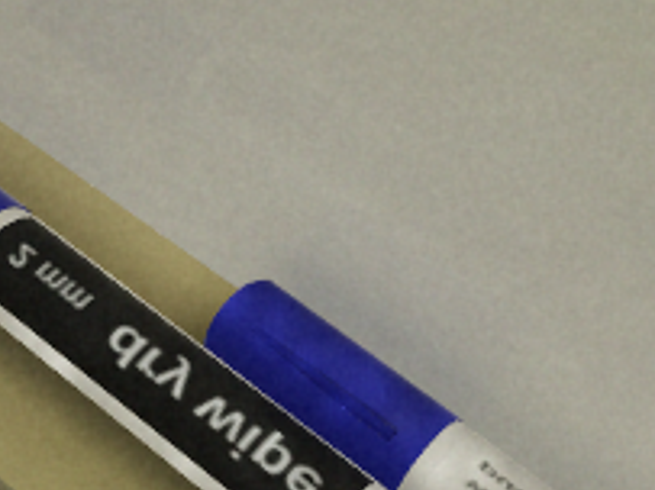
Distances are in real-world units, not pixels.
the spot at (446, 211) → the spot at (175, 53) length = 51 mm
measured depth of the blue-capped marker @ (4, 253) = 210 mm
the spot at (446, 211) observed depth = 182 mm
